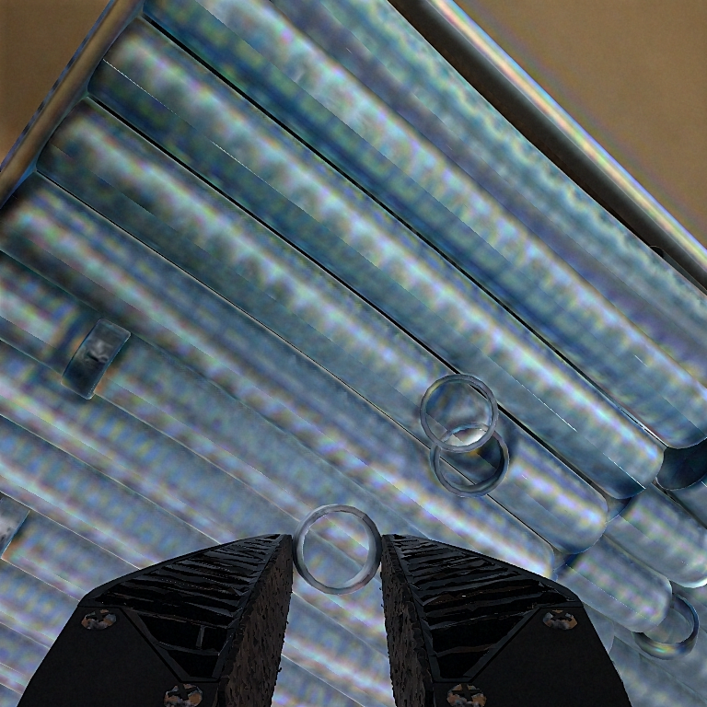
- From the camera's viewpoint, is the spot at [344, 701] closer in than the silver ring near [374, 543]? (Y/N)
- N
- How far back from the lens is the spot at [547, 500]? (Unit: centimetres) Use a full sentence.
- The camera sees the spot at [547, 500] at a depth of 19.5 centimetres.
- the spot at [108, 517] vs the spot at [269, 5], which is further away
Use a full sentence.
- Of the two, the spot at [108, 517] and the spot at [269, 5], the farther is the spot at [108, 517].
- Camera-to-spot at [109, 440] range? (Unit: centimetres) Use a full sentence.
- The spot at [109, 440] is at a depth of 18.7 centimetres.
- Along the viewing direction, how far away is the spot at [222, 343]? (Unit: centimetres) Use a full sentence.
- The camera is separated from the spot at [222, 343] by 17.7 centimetres.
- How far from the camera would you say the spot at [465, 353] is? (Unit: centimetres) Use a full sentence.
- By my estimate, the spot at [465, 353] is 17.9 centimetres from the camera.
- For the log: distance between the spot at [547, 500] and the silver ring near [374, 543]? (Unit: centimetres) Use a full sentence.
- Between the spot at [547, 500] and the silver ring near [374, 543], the distance is 5.3 centimetres.
